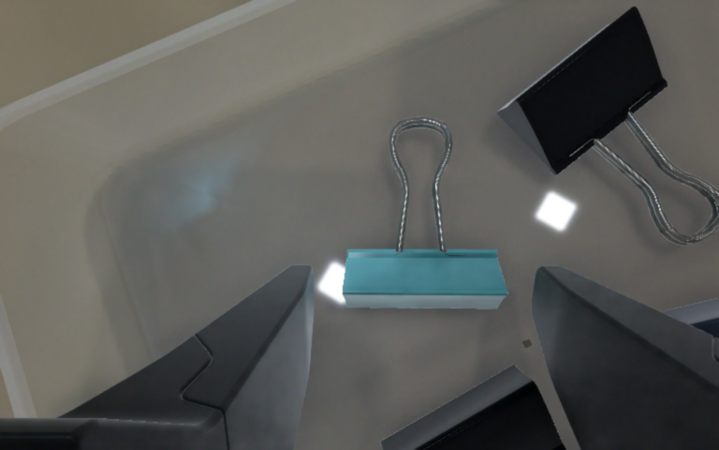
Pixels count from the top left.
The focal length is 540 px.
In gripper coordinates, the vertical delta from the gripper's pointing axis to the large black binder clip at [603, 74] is 4 centimeters up.
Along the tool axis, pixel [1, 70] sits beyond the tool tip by 5 centimeters.
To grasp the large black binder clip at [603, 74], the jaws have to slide right.
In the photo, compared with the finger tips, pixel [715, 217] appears higher.
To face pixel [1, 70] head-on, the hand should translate 10 centimeters left and 4 centimeters up.
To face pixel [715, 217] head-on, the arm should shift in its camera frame up.
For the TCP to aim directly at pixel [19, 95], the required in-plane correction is 10 centimeters left and 3 centimeters up.
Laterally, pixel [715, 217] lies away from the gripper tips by 6 centimeters right.
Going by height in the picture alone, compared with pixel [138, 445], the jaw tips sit higher.
